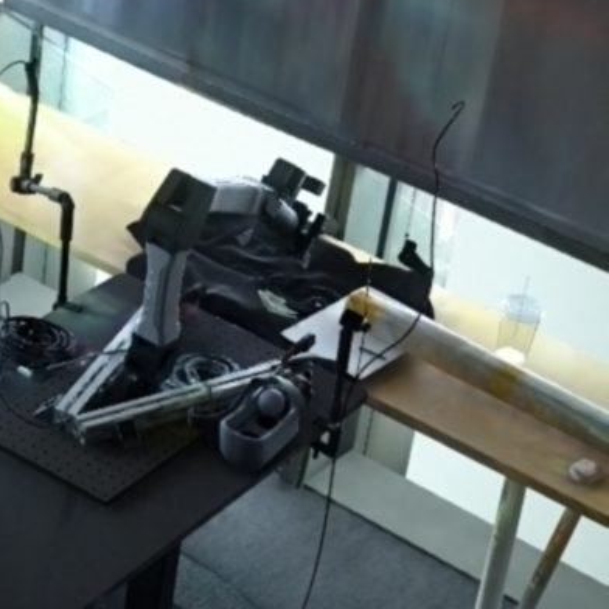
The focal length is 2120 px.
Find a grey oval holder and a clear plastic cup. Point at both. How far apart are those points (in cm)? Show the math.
Grey oval holder: pixel (246, 420), depth ≈ 379.7 cm
Clear plastic cup: pixel (518, 313), depth ≈ 413.3 cm
Difference across the image ≈ 58.0 cm
Depth difference = 413.3 - 379.7 = 33.6 cm
Distance = √(difference across the image² + depth difference²) = √(58.0² + 33.6²) = 67.0 cm
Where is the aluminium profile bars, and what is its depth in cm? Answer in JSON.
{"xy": [137, 409], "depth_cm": 376.0}
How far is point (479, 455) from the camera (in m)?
3.92
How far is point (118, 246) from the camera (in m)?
4.44
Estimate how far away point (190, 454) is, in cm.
374.8
